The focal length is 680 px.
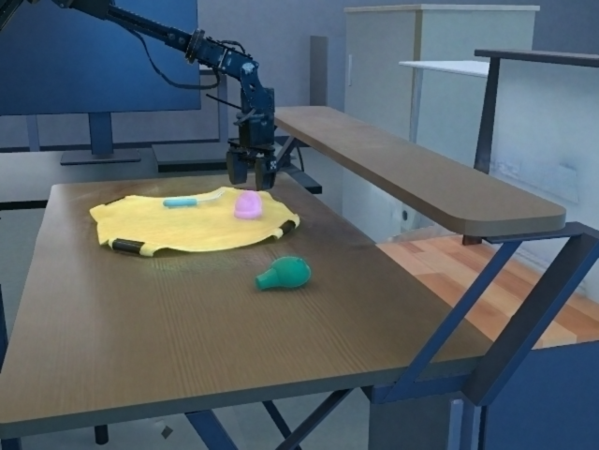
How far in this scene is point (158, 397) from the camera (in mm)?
542

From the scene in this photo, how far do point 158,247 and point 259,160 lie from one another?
0.19 metres

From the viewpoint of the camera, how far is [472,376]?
24.01 inches

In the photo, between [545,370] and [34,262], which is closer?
[34,262]

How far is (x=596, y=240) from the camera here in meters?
0.57

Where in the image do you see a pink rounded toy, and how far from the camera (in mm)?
(250,200), 1016 mm

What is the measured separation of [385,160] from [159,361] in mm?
371

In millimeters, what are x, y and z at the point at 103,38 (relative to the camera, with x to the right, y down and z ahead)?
(-524, -497, 1814)

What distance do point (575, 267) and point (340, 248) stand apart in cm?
36.9

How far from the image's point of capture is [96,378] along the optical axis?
1.875 ft

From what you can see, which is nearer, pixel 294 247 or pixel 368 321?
pixel 368 321

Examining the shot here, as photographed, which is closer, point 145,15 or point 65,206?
point 65,206

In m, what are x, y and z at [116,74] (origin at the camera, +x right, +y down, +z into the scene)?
(-0.498, -0.409, 1.848)

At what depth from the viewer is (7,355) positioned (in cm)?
60.9

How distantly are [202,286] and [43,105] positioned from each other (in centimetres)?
125.9

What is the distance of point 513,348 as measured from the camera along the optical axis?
0.59 m

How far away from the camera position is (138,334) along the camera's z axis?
0.65 m

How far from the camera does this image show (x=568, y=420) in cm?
96.7

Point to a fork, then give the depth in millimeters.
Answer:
(165, 203), 1079 millimeters
